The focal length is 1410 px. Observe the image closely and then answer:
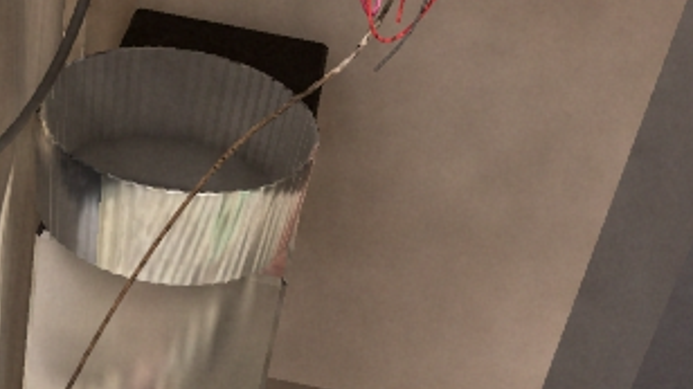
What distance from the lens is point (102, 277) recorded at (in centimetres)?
95.9

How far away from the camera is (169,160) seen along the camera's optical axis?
3.430 ft

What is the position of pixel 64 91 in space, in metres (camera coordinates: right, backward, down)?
(-0.200, -0.992, -0.074)

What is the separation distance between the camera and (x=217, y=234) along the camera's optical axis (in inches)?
35.77

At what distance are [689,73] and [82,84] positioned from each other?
1.605ft

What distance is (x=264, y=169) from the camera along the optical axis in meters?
1.05

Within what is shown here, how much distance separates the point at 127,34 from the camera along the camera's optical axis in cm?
120.9

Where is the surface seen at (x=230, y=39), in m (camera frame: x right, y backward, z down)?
(-0.101, -1.236, -0.135)

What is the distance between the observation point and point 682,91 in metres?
0.67

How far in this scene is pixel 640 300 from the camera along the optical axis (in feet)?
2.16

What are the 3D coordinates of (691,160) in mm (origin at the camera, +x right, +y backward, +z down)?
(146, -626, -14)

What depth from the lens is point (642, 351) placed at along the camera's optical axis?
0.64 m

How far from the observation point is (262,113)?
1042mm
